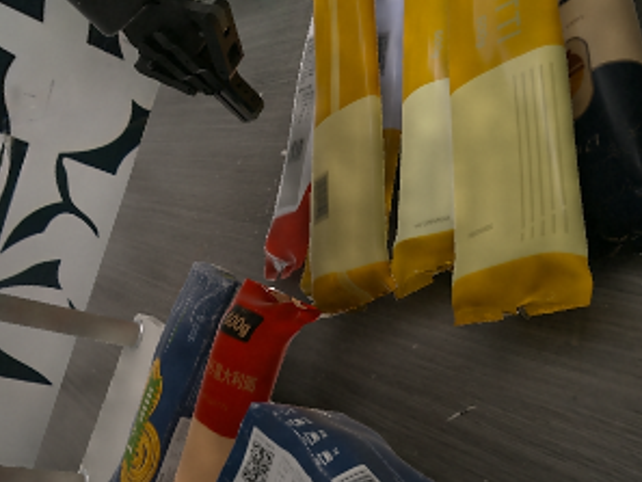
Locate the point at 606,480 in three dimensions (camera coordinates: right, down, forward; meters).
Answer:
(0.144, 0.122, 0.361)

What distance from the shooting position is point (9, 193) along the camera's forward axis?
3.124 feet

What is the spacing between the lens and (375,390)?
19.73 inches

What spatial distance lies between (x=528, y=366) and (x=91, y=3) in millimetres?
384

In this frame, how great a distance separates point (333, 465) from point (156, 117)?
73.2 centimetres

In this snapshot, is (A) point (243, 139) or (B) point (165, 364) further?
(A) point (243, 139)

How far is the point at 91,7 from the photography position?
502mm

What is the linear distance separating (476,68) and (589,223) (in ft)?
0.42

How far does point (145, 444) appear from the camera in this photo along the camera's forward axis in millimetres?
520

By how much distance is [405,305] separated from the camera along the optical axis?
0.50 metres

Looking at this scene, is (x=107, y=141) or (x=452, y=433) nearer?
(x=452, y=433)

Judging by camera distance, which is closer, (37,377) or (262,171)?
(262,171)

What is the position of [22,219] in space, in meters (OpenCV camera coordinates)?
(-0.419, -0.031, 0.967)

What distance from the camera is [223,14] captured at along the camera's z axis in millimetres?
509

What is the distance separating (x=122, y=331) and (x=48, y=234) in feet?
1.34

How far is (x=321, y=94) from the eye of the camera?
1.845 feet

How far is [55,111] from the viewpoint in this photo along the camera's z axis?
0.98 metres
